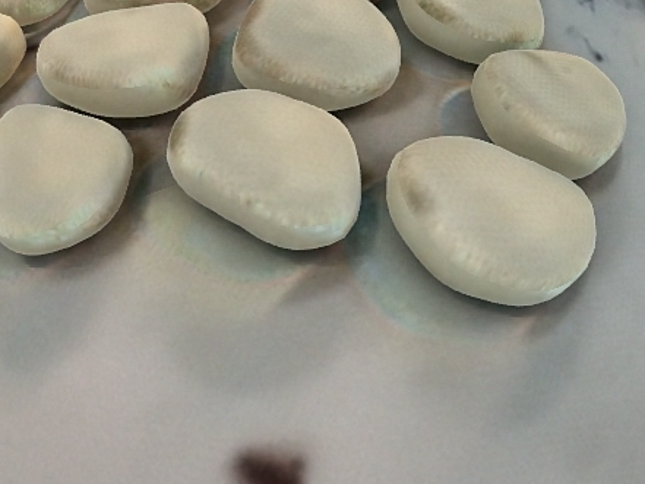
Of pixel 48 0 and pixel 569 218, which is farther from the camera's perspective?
pixel 48 0

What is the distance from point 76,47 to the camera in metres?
0.119

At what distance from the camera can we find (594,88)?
120 millimetres

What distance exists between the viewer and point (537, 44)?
0.454ft

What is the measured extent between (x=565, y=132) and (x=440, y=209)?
0.049m

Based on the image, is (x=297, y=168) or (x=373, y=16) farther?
(x=373, y=16)

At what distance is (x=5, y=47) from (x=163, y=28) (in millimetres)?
71

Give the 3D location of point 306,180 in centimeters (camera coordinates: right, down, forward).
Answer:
(-0.4, -1.4, 10.3)

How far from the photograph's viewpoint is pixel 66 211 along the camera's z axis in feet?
0.335

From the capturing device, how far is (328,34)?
12.6 cm

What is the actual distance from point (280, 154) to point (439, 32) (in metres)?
0.078

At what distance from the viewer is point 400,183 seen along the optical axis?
4.31 inches

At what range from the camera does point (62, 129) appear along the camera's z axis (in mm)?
108

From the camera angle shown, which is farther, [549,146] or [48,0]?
[48,0]

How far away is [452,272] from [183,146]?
7.2 centimetres

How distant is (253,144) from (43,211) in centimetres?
5.8

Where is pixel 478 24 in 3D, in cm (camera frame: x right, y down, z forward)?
(5.3, -7.2, 13.2)

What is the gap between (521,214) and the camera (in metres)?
0.102

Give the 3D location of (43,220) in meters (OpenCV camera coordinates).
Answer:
(-0.072, -0.003, 0.100)

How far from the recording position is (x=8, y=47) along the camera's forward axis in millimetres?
129

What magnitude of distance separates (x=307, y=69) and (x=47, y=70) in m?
0.086
